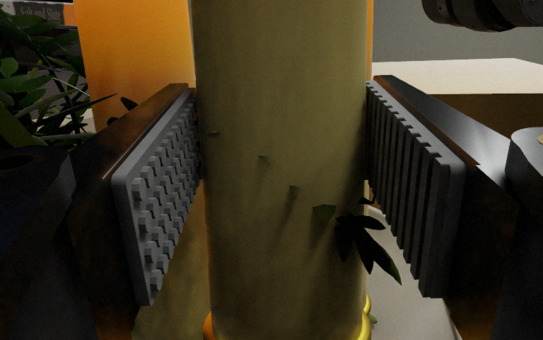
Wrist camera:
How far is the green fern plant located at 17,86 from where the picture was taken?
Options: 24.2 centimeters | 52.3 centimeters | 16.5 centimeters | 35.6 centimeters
16.5 centimeters
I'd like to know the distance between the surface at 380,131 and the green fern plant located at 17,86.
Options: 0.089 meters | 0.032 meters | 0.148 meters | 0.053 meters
0.148 meters
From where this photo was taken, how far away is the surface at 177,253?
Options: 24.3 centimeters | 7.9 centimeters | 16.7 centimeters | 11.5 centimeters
16.7 centimeters
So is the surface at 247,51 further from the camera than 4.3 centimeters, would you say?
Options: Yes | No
Yes
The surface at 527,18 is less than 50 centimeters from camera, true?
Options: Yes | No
Yes
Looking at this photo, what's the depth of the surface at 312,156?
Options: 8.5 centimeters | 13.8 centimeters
8.5 centimeters
